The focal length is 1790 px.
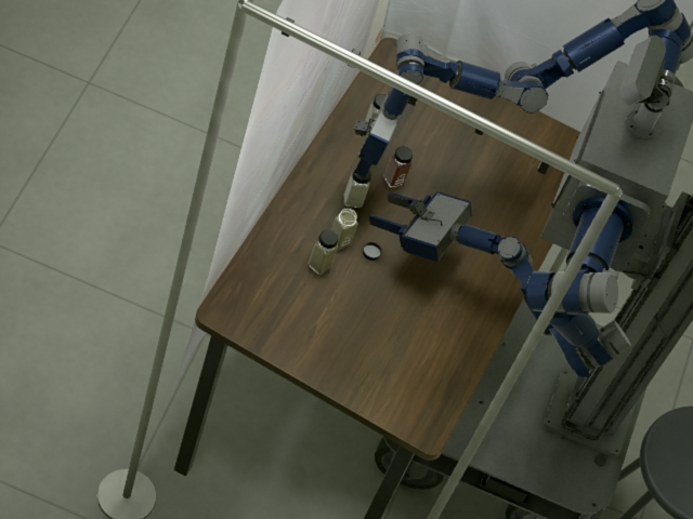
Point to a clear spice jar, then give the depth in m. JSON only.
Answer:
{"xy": [355, 196], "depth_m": 3.918}

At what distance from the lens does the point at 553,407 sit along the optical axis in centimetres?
421.2

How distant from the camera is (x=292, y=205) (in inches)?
154.45

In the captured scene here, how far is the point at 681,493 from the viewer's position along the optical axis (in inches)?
159.36

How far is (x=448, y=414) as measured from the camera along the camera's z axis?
3.708m

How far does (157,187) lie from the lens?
4790mm

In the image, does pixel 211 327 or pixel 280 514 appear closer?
pixel 211 327

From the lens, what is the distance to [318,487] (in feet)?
14.404

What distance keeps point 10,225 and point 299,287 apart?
1.133 m

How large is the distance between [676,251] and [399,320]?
61.2cm

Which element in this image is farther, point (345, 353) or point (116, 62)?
point (116, 62)

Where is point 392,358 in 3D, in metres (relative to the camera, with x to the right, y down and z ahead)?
(0.096, 0.208, 3.756)

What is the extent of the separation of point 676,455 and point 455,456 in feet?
1.660

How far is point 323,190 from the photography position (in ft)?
13.003

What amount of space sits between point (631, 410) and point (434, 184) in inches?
29.29

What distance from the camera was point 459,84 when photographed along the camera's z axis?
3632 millimetres

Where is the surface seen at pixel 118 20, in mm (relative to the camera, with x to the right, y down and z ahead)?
(-647, -681, 5086)
